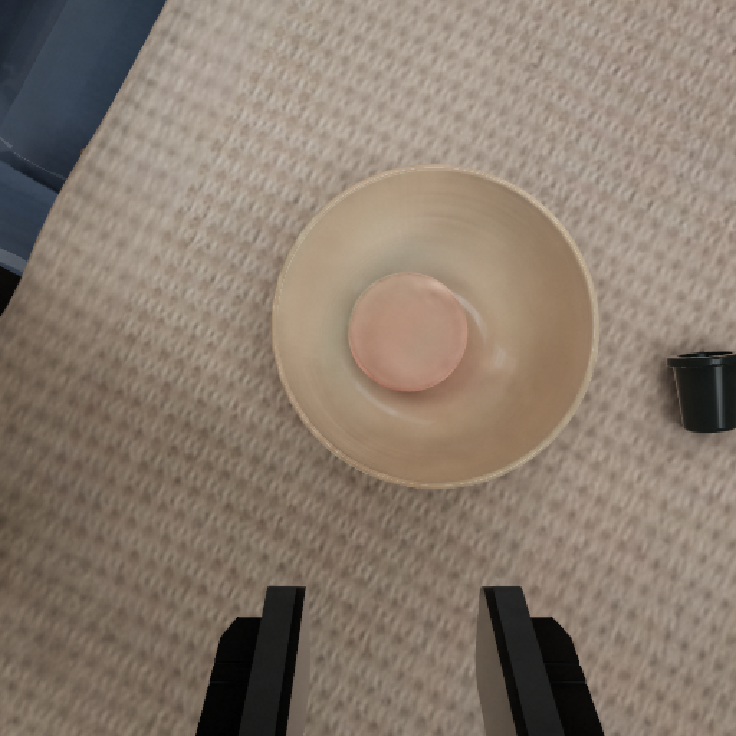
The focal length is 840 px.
How far into the scene is the beige bowl at pixel <420, 443>, counting from the camera, in cm? Number only.
34
Taking depth into account, what's the distance between the beige bowl at pixel <420, 443> and the pink disc at pixel <403, 325>, in cm? Number only.
5
Any idea how far the spot at pixel <286, 434> is from the spot at pixel <65, 561>, in cm? Number only.
10
Give me the depth of the spot at pixel <447, 713>. [cm] Number only.
34
Find the distance between the pink disc at pixel <403, 325> and the camera. [cm] Number only.
34
Please report the distance between the lens and the spot at pixel <286, 434>. [cm] Number only.
35
Camera distance of the spot at pixel <344, 160>, in cm? Number only.
36
Estimate the camera's range to the spot at pixel <125, 456>. [cm] Number only.
35
